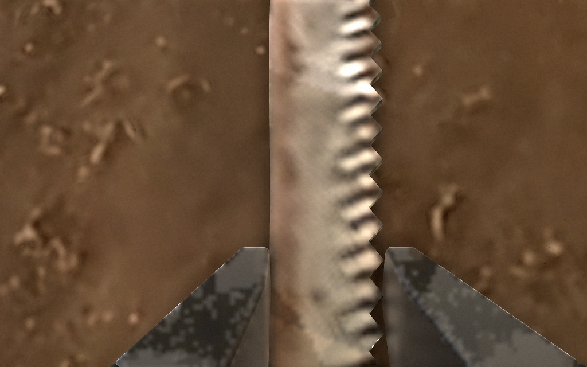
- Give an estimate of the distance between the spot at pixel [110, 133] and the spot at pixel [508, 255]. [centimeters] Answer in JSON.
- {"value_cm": 8.8}
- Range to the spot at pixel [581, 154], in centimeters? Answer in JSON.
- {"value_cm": 11.8}
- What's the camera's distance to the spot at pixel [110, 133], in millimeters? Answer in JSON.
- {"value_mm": 131}
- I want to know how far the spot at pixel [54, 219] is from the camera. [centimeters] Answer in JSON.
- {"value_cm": 12.7}
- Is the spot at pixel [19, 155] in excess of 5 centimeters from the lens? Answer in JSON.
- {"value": true}
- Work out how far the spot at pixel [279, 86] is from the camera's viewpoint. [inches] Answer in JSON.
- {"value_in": 4.0}
